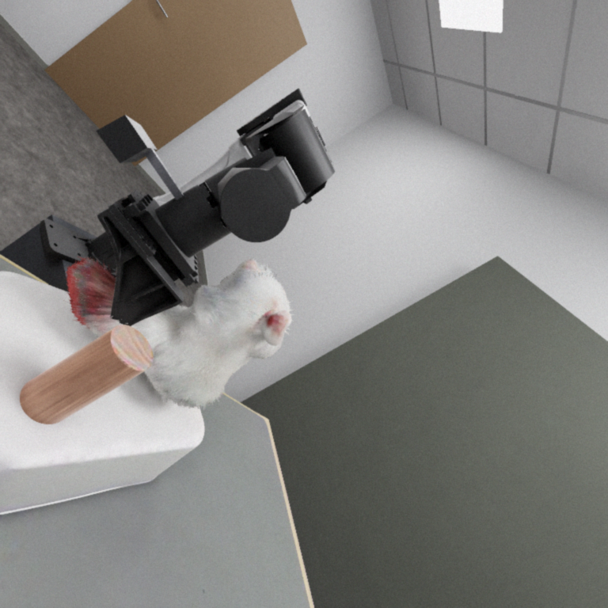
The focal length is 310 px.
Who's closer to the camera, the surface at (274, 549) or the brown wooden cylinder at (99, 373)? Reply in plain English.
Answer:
The nearer one is the brown wooden cylinder at (99, 373).
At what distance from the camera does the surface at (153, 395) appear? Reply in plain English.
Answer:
That's 397 millimeters.
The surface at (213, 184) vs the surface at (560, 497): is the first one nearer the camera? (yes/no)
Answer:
yes
